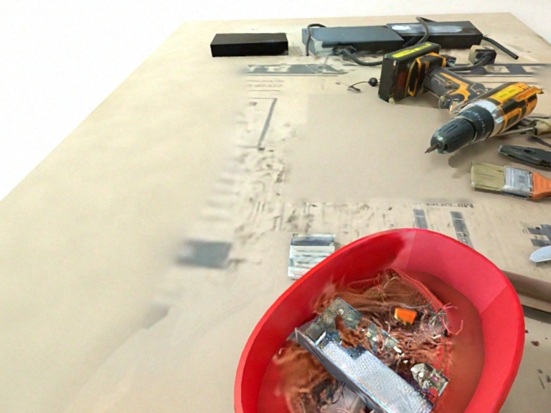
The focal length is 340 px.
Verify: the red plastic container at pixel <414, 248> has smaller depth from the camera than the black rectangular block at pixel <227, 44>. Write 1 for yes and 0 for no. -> 1
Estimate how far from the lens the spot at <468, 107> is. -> 515 mm
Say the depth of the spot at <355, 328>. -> 269 mm
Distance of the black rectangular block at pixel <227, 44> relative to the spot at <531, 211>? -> 783 mm
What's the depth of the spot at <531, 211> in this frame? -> 425 mm
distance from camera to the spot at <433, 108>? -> 633 mm
